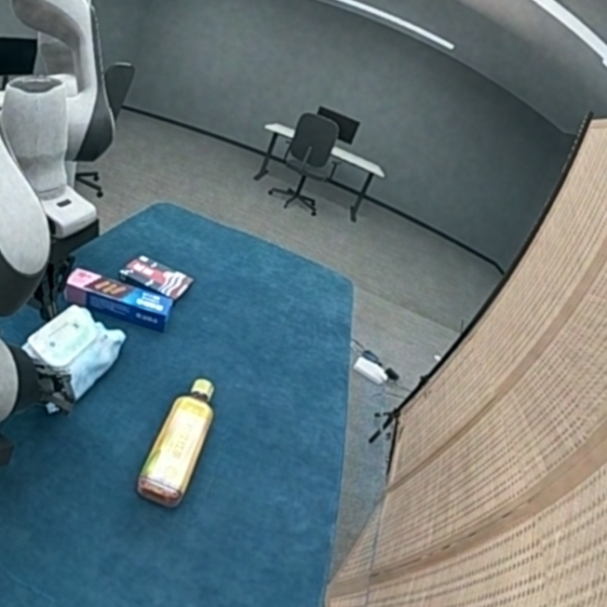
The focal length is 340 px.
The distance between the camera and the point at (375, 569) comes out to 76.8 centimeters.
The distance between the camera and the point at (74, 560) comes out to 25.7 centimeters.
The distance between the camera and the point at (309, 338) comes out to 80.0 centimeters.
The distance between the camera and the point at (458, 561) comes out to 53.5 centimeters.
The distance between the camera and the point at (259, 288) comes out to 88.1 centimeters.
The distance between the camera and the point at (165, 215) comes out to 98.6 centimeters.
The point at (571, 300) appears at a camera distance of 77.5 centimeters.
The actual distance between the point at (375, 569) and the point at (74, 560) is close to 83.5 centimeters.
